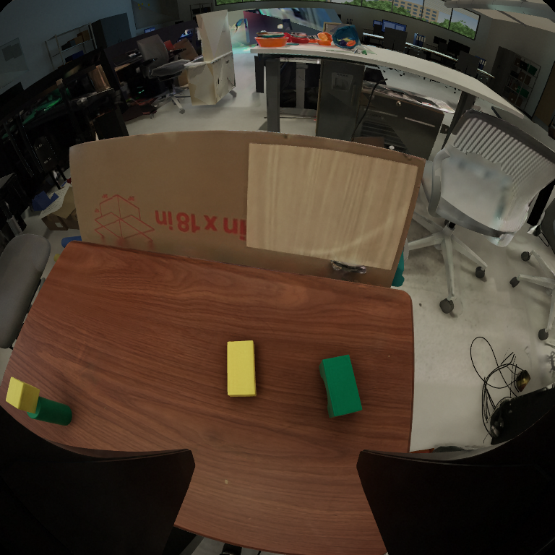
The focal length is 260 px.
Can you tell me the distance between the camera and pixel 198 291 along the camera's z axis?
1.097ft

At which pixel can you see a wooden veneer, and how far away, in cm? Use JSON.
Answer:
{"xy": [370, 226], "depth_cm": 33.4}

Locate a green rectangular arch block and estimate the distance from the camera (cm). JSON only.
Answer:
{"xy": [339, 394], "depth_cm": 23.6}

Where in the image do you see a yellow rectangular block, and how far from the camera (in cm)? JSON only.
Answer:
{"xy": [242, 377], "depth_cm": 26.0}

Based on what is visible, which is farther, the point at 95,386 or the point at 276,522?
the point at 95,386

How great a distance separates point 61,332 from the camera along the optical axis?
29.6cm

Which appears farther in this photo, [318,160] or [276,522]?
[318,160]

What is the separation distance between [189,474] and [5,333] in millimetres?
959

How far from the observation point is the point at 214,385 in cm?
26.9

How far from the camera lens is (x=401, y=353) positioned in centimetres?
28.5

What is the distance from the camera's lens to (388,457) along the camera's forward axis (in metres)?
0.067

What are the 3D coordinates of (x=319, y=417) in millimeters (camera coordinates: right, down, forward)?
(44, 147, 250)

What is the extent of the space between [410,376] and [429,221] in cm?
123.1

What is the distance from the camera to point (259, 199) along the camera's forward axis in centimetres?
34.7

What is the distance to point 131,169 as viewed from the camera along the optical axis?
35.8 cm

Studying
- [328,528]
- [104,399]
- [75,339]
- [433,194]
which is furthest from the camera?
[433,194]

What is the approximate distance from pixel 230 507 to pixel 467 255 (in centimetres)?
147.6

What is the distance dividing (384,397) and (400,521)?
0.759 ft

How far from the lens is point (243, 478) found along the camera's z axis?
0.700 ft

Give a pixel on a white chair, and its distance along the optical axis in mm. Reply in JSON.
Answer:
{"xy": [496, 181], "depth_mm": 674}

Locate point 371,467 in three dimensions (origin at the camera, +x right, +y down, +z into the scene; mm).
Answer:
(36, 72, 78)

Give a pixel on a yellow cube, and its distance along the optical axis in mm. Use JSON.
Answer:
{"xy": [29, 393], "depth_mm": 174}

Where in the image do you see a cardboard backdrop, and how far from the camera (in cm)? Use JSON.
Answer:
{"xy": [160, 191], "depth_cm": 37.0}
